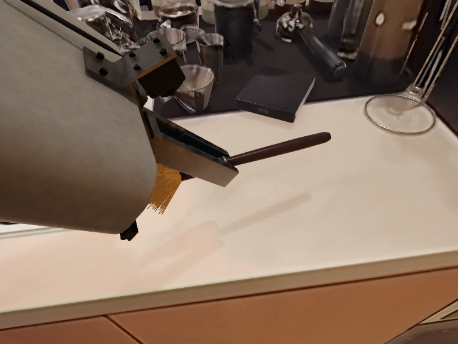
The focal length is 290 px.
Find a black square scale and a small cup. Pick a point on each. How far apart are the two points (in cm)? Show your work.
Black square scale: pixel (278, 98), depth ≈ 39.5 cm
Small cup: pixel (214, 60), depth ≈ 42.2 cm
Offset in the image plane ≈ 10.9 cm
Depth offset = 42.2 − 39.5 = 2.7 cm
Straight-line distance = √(offset in the image plane² + depth offset²) = √(10.9² + 2.7²) = 11.2 cm
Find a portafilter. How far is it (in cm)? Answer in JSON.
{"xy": [293, 31], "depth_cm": 52.8}
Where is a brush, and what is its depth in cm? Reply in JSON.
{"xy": [233, 160], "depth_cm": 24.4}
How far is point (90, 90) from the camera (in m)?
0.133
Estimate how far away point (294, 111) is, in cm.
37.4
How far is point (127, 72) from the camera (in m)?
0.156
